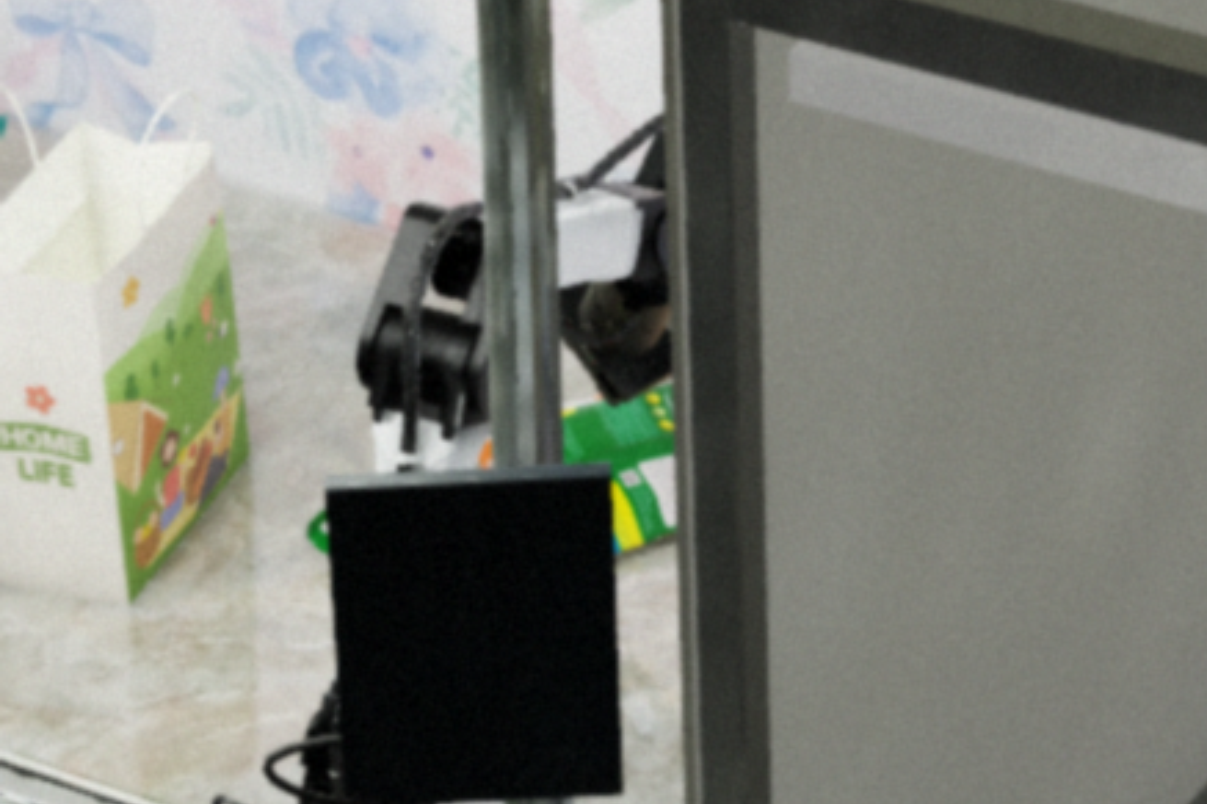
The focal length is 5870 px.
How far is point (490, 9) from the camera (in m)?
3.119
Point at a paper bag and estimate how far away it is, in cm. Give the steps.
Location: (106, 357)
Endpoints: (125, 138), (125, 605)
Size in the image = 605 - 138 = 467 px
True size ≈ 34.0 cm
Depth = focal length * true size / size in the image = 5870 * 34.0 / 467 = 427.4 cm
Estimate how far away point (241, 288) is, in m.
4.575
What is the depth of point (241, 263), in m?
4.607
